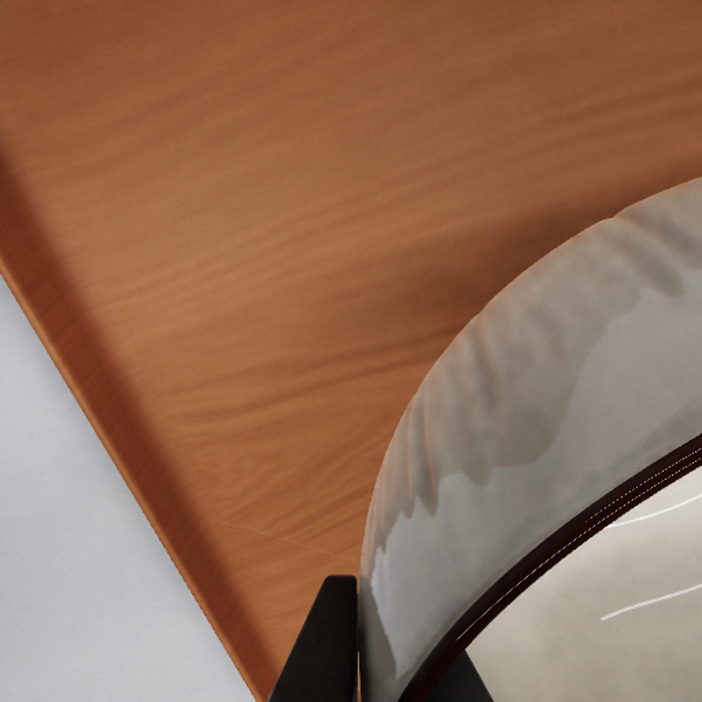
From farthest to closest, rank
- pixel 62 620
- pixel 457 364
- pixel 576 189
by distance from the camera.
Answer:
pixel 62 620
pixel 576 189
pixel 457 364

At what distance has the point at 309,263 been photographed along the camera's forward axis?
0.16m

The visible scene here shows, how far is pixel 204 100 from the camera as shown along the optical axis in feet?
0.44

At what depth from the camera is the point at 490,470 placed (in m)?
0.07

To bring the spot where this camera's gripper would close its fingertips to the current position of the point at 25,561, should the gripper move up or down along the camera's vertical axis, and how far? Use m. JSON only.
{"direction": "down", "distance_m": 0.026}

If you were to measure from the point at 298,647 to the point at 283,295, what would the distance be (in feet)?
0.30

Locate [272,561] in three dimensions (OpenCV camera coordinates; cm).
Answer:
(-2.3, 6.2, 21.4)

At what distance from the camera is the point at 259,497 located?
198mm

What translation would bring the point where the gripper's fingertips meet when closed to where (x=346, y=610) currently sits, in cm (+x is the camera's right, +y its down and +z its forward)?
(-0.3, -0.2, -1.0)

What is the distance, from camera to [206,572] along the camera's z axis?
0.20m

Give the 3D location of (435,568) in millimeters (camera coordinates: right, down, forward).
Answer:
(8, 20, 66)

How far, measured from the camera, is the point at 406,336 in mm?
174

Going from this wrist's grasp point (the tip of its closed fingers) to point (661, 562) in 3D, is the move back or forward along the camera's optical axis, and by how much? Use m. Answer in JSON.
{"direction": "forward", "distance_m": 0.047}

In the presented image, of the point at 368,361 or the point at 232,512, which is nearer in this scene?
the point at 368,361

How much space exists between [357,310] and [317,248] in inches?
0.74

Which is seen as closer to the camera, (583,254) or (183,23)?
(583,254)

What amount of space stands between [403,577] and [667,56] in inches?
4.85

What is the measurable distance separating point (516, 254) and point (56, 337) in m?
0.10

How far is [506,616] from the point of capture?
0.14 meters

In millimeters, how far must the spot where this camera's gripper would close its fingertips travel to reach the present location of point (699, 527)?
81

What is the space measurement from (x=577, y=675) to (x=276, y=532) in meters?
0.10

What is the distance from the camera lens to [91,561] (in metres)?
0.21

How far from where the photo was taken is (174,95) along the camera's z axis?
133mm

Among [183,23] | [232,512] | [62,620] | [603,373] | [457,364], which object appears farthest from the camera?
[62,620]

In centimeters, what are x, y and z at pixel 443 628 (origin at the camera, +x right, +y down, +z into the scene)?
(0.8, 2.4, 6.2)

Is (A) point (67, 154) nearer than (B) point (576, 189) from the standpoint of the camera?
Yes

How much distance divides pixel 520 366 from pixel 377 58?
88mm
